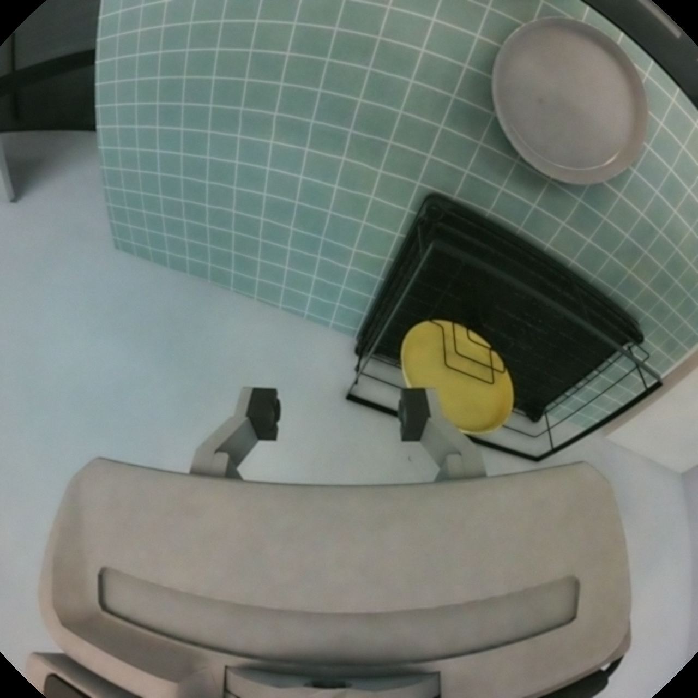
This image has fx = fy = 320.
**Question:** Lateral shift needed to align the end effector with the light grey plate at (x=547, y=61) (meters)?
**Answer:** 0.204 meters to the right

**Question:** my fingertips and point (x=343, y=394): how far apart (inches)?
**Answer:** 14.9 inches

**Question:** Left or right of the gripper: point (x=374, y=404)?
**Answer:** Right

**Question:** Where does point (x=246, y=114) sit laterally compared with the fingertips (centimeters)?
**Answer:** 12.8 centimeters to the left

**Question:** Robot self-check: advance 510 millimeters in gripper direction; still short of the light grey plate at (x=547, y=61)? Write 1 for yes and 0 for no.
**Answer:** 0

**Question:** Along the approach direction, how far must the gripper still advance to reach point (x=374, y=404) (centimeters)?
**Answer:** 22.5 centimeters

